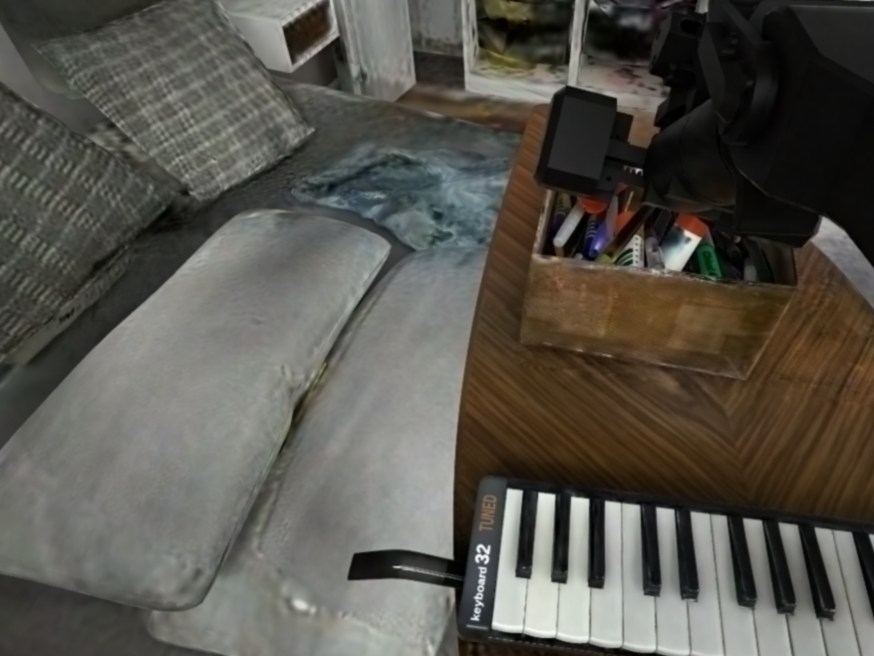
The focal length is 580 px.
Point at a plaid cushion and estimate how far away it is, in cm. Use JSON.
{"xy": [174, 44], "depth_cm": 139.8}
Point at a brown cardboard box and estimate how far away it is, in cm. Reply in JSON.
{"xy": [643, 311], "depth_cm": 45.5}
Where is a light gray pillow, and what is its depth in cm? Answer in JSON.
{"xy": [173, 392], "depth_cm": 72.7}
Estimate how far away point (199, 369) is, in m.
0.753
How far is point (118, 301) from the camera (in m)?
1.228
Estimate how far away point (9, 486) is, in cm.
66.0
